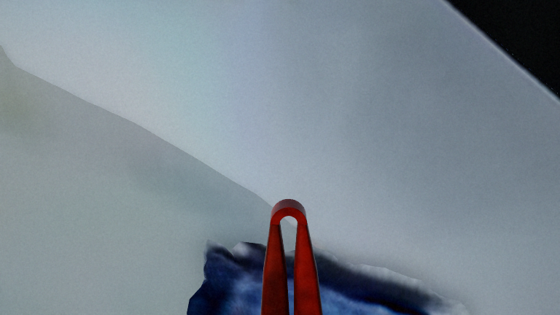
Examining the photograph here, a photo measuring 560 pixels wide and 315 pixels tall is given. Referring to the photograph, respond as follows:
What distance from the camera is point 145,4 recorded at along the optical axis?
28.7 centimetres

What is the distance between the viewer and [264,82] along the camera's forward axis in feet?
0.98

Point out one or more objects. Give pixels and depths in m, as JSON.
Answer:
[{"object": "red thread scissors", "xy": [303, 294], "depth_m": 0.210}]

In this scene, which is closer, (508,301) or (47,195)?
(47,195)

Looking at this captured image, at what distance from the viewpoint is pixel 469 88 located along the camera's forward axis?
0.30 meters

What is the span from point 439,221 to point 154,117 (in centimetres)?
15.9

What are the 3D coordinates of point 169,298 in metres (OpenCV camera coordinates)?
(-0.059, 0.075, 0.319)

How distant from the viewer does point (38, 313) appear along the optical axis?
0.32 meters

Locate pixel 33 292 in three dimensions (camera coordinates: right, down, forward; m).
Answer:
(-0.130, 0.071, 0.314)

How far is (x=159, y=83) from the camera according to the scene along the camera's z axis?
297mm

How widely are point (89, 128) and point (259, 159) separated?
87 millimetres

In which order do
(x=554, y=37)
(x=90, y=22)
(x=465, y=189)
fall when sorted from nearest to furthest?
1. (x=90, y=22)
2. (x=465, y=189)
3. (x=554, y=37)

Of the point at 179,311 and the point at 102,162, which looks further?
the point at 179,311

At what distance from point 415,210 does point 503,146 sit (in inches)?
2.19

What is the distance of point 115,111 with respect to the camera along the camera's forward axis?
0.985 feet

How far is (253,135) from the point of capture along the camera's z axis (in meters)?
0.30

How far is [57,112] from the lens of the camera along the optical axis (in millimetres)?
297

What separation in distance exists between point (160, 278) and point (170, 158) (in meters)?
0.06
